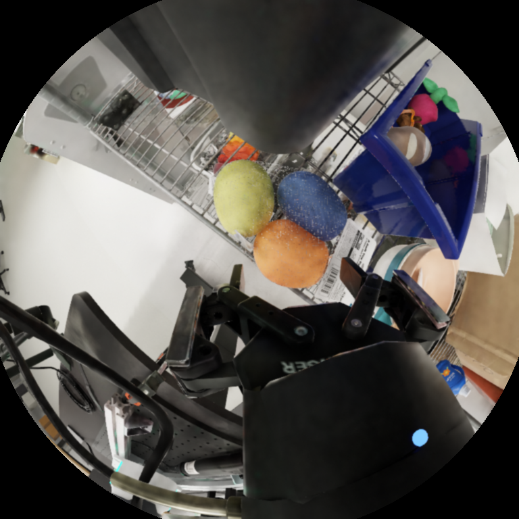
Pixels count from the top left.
To have my jaws aim straight at the magenta toy at pixel <424, 119>, which way in my camera view: up or down? Answer: up
To have my jaws aim straight at the spot at <288, 128>, which way in my camera view: up or down? Answer: up
To have my jaws aim straight at the spot at <396, 219>, which way in my camera view: up or down? Answer: up
To have my jaws aim straight at the spot at <414, 144>, which way in my camera view: up or down? Answer: up
Which way to the magenta toy at pixel <424, 119> from the tool tip, left or right? Answer: right
From the camera, how far is the spot at <288, 128>? Answer: 14.5 cm
Tell me the sideways offset of the spot at <414, 144> relative to the end effector. Answer: right 16.8 cm
